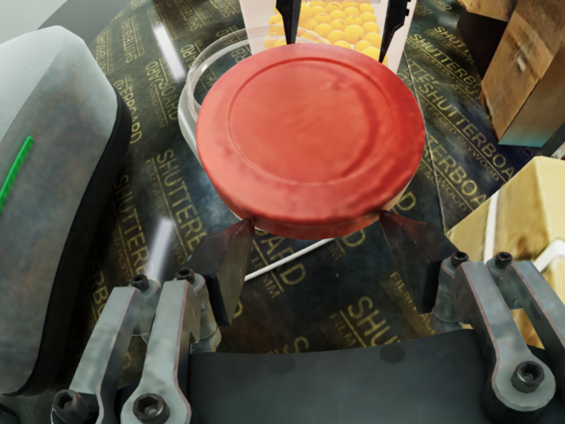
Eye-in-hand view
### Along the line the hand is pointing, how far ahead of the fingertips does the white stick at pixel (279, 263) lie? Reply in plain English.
Looking down the gripper's axis, the fingertips are behind the white stick at pixel (279, 263) by 0.189 metres.

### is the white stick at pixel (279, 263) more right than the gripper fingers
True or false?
False

